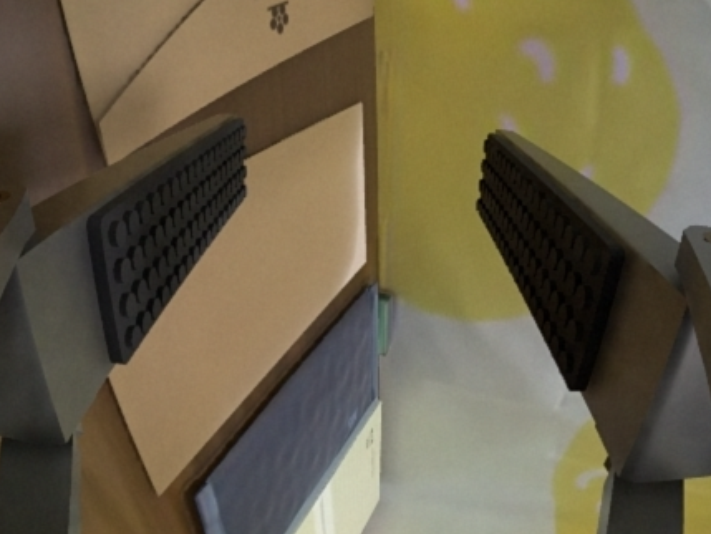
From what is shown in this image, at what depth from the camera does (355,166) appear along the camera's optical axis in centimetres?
31.7

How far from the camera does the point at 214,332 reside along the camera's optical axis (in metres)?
0.216

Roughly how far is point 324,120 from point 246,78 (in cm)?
7.3

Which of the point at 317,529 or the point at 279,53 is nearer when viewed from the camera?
the point at 279,53

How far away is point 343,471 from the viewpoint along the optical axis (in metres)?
0.382

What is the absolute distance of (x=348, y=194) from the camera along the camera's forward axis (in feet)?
1.036

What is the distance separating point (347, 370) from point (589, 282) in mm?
296

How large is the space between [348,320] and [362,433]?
4.52 inches

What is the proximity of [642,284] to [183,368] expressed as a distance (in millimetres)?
181

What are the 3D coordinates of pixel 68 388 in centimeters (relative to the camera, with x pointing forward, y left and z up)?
(5.3, 3.2, -1.3)

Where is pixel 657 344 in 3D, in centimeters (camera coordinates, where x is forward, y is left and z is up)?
(4.7, -3.0, -0.7)

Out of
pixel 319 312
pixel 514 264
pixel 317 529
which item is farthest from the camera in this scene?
pixel 317 529

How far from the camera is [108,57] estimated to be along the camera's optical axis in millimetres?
140

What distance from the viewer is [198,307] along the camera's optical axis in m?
0.203

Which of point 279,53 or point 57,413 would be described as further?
point 279,53

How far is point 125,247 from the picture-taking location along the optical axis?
2.50 inches

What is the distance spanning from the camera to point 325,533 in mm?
370
